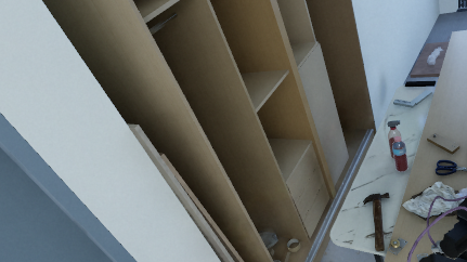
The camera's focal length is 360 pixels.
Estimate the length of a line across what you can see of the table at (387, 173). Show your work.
Real span ≈ 23.4 cm
Edges: (360, 165), (408, 179)
Span in the image = √((408 − 360)² + (179 − 165)²) = 50 px
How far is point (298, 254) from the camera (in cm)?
227.2
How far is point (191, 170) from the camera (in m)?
1.57
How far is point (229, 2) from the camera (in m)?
1.84
